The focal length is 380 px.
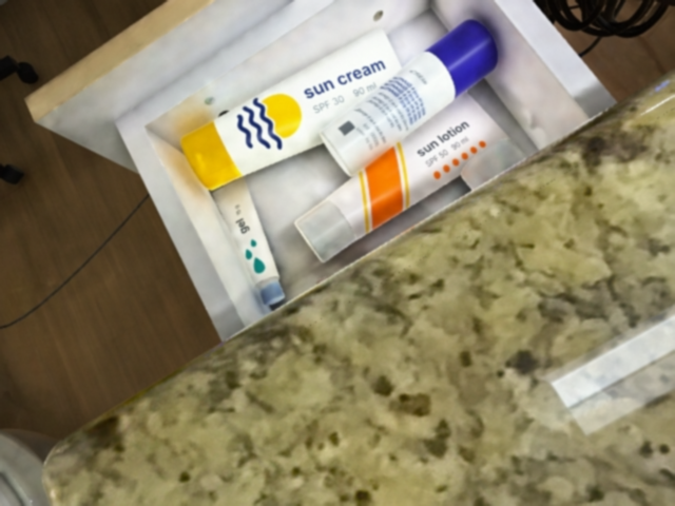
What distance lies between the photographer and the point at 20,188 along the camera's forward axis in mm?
1169

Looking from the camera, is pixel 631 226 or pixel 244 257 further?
pixel 244 257

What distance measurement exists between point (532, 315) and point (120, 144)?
0.902 ft

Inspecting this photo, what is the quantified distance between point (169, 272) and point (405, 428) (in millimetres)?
1048

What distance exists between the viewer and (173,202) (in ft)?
0.753

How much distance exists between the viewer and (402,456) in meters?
0.124

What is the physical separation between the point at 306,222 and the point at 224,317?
0.242 feet

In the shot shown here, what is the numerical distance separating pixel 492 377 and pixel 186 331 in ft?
3.356

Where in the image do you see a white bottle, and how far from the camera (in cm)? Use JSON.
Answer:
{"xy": [401, 116], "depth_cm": 23.5}

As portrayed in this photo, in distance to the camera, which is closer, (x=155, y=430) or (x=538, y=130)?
(x=155, y=430)

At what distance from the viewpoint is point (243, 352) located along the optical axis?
0.138 meters

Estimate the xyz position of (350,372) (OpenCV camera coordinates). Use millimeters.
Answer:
(5, 41, 130)

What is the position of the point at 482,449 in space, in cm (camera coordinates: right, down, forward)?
(4.6, 6.2, 12.1)

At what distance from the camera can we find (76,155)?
1153 mm

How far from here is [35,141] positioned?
118.4 centimetres

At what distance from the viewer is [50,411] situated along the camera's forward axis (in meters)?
1.055

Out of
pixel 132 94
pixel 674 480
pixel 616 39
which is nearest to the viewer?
pixel 674 480

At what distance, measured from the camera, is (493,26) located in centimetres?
22.8
